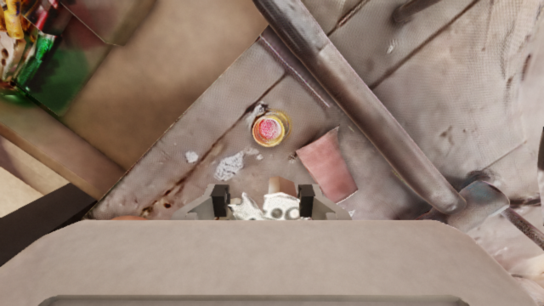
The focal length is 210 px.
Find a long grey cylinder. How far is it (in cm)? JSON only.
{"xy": [356, 99], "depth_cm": 19.0}
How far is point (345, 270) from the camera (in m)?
0.080
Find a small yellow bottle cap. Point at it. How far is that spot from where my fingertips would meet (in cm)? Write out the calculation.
Where the fingertips would meet: pixel (263, 191), depth ≈ 15.8 cm
Small yellow bottle cap: pixel (271, 133), depth ≈ 22.4 cm
Forward = object depth - fingertip depth = 22.4 - 15.8 = 6.6 cm
Right of the fingertips ≈ 0.6 cm
Down from the fingertips ≈ -5.0 cm
Distance = sqrt(forward^2 + right^2 + down^2) = sqrt(6.6^2 + 0.6^2 + (-5.0)^2) = 8.3 cm
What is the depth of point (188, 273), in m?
0.079
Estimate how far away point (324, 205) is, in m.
0.129
